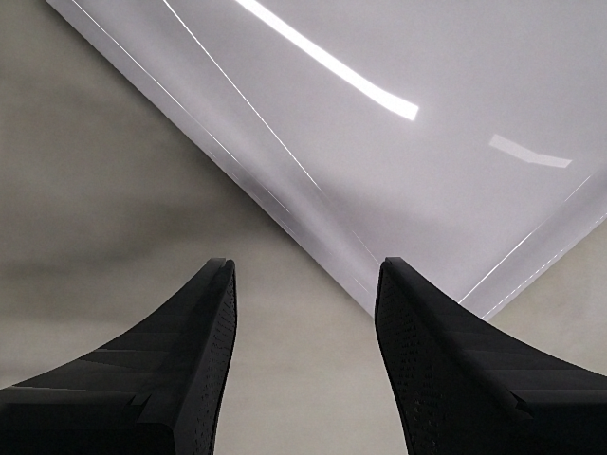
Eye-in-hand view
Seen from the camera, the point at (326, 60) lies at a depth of 5.2in.
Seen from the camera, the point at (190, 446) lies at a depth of 2.5in.
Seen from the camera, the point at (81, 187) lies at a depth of 5.1in.
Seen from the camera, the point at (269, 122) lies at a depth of 5.4in.
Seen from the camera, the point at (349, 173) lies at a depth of 6.1in.
